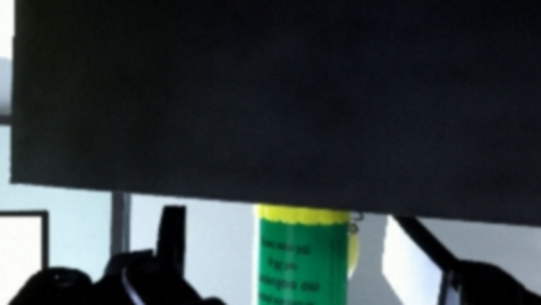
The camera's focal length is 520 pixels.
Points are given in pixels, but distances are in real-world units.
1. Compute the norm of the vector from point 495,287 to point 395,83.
I'd say 7.4 cm.
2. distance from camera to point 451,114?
About 6.7 cm.
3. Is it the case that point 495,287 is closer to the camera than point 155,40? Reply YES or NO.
NO
